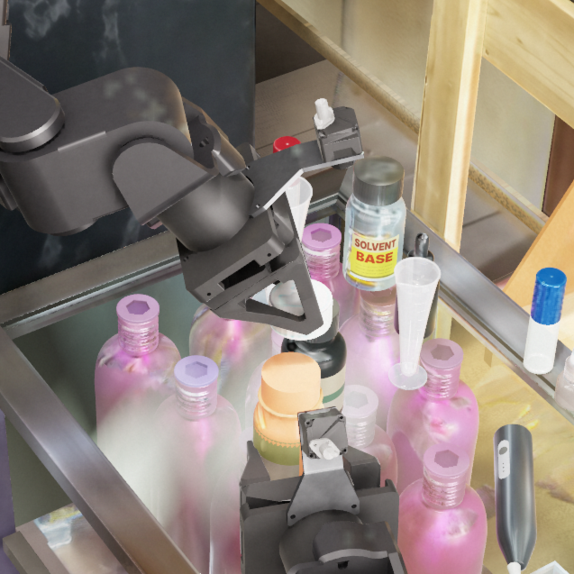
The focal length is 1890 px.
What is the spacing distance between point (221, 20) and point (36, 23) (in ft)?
0.776

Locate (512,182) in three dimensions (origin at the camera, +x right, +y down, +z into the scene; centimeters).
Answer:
(37.8, -17.5, 316.9)

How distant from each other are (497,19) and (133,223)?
67.1cm

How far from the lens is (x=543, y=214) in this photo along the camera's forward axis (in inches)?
122.79

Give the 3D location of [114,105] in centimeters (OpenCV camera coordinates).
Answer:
(-10.0, -10.5, 109.9)

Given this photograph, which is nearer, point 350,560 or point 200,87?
point 350,560

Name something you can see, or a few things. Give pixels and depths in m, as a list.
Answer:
- grey capped container (363, 223): 1.582 m
- blue capped cylinder (534, 363): 1.545 m
- tall plastic measuring cylinder (422, 271): 1.492 m

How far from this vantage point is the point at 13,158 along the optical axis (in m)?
1.092

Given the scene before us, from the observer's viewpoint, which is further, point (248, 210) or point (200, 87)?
point (200, 87)

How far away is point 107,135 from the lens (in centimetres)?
108.3

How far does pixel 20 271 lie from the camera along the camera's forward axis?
2140mm

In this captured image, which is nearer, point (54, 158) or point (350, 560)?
point (54, 158)

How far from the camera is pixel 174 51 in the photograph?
208.6 centimetres

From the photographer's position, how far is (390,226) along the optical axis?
5.195ft

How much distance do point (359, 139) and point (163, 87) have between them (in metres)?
0.121

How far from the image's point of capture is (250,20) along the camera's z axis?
6.968 ft

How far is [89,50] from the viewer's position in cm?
201.6

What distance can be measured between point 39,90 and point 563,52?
2.039 feet
